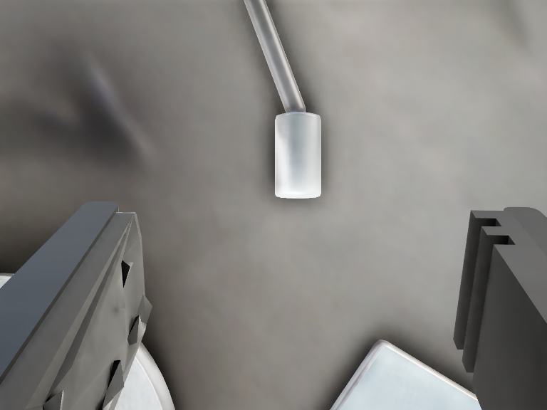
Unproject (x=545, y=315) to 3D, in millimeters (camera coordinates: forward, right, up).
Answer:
(46, 20, -8)

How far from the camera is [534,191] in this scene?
0.15m

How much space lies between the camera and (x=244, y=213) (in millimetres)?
148

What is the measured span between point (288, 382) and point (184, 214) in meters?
0.05

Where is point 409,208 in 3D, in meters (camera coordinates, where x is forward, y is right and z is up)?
(0.147, 0.033, -0.001)

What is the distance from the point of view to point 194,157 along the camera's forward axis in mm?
149

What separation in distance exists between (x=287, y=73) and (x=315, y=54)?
0.01 meters

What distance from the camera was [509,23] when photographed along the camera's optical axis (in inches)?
5.87

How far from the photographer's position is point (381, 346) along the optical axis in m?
0.14

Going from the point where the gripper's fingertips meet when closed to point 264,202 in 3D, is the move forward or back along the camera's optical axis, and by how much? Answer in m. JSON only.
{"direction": "forward", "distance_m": 0.080}

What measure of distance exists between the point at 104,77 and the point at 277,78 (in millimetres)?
43

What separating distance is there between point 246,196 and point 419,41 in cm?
5.6

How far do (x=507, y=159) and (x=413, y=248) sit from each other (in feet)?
0.10

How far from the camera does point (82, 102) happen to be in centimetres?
15.0

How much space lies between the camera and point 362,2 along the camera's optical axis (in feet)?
0.49

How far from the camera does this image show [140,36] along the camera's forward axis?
151 mm

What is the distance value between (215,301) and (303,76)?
58 mm

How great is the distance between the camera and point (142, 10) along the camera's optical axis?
0.15 metres

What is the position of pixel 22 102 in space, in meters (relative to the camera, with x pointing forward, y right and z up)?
(0.151, -0.062, 0.025)

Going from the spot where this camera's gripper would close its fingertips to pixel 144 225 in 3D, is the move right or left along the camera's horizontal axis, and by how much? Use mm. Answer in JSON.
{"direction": "left", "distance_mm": 35}

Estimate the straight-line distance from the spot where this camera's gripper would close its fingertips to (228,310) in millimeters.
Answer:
82

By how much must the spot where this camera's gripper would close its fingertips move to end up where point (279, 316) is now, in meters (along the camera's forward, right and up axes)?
(0.079, -0.002, -0.019)
